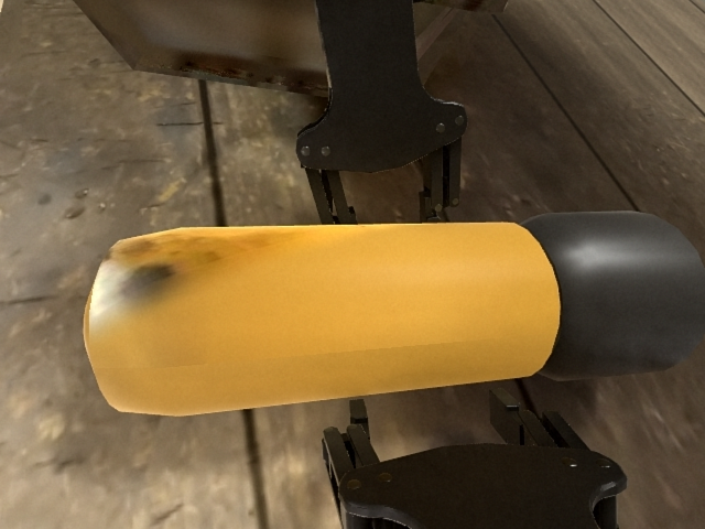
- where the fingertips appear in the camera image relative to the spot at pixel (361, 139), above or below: Below.
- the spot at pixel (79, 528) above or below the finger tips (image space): Below.
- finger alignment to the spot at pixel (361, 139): Left 1 inch and up 5 inches.
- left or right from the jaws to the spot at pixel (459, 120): Right.
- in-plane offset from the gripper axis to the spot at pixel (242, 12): Left 5 inches and up 10 inches.
